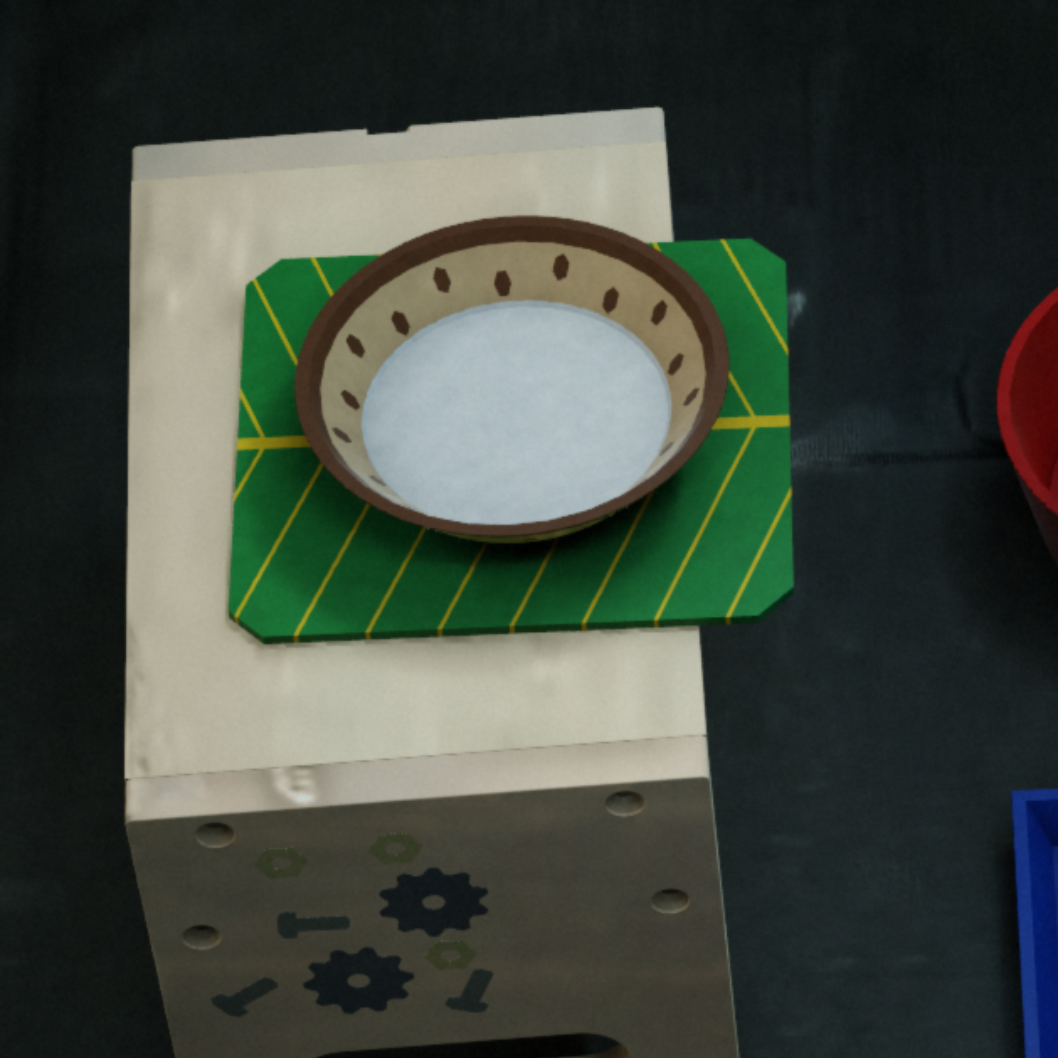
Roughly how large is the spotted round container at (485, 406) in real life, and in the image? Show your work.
True size ~ 9.7 cm
Opposite edges: (294, 379), (728, 379)
Size in the image = 728 - 294 = 434 px
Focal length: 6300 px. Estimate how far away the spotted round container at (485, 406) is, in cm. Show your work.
Distance = focal length * true size / size in the image = 6300 * 9.7 / 434 = 140.8 cm
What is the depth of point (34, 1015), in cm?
149.6
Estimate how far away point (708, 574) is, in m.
1.406
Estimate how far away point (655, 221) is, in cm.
148.3
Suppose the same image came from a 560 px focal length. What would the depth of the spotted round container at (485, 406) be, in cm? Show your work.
Distance = focal length * true size / size in the image = 560 * 9.7 / 434 = 12.5 cm
